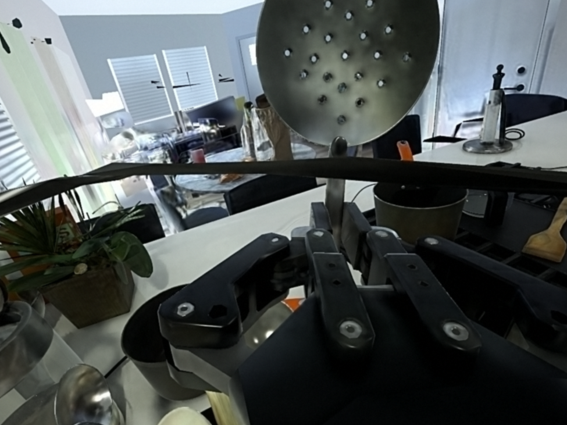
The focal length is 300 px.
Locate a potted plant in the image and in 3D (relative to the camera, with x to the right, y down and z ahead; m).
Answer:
[81,297], at (-0.427, 0.181, 0.615)

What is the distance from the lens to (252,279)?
105 mm

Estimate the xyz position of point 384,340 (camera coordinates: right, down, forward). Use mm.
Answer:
(26, 34, 78)

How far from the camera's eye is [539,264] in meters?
0.59

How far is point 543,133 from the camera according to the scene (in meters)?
1.35

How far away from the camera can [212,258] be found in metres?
0.83

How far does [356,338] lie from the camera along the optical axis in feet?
0.23

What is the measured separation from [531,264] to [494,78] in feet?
2.94

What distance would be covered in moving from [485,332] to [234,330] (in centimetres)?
6.9

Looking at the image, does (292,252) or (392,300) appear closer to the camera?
(392,300)

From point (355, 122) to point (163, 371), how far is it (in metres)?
0.43

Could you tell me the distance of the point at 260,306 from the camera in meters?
0.12

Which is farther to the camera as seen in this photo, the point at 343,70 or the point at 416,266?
the point at 343,70

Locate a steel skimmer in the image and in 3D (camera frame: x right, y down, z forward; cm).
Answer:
(385, 10), at (4.5, -8.9, 13.2)

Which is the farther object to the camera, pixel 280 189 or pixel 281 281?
pixel 280 189

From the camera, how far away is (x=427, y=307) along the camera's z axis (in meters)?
0.08

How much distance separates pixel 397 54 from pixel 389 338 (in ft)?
0.41

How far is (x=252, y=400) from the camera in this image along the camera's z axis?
0.06 metres

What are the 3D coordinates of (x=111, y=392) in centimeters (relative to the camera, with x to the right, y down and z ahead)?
(-29.6, 31.0, 50.0)
